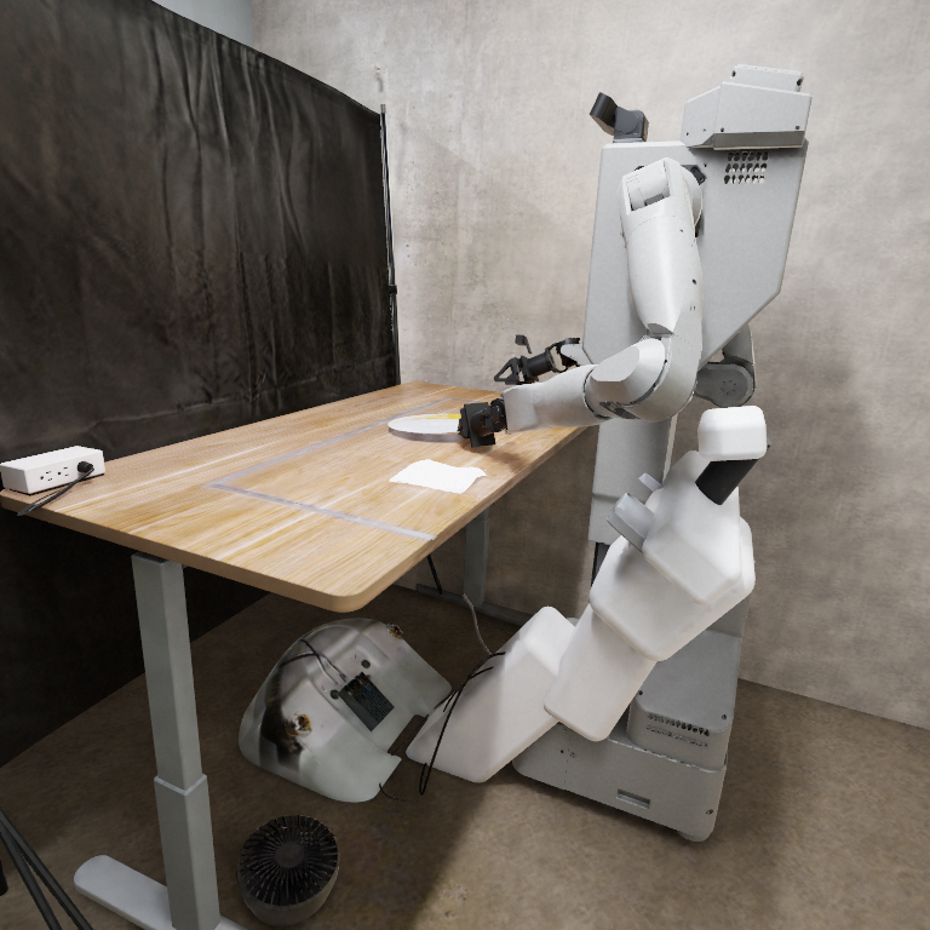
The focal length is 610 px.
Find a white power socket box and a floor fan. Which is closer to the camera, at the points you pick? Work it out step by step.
White power socket box: at (85, 461), depth: about 110.3 cm
Floor fan: at (277, 866), depth: about 125.6 cm
Comparison: 110.3 < 125.6
Answer: white power socket box
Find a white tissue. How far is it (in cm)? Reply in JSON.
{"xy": [435, 474], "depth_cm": 123.0}
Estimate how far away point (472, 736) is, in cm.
156.4
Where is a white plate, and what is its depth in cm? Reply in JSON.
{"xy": [431, 425], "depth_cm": 163.6}
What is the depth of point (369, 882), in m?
1.326
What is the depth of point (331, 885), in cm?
125.9
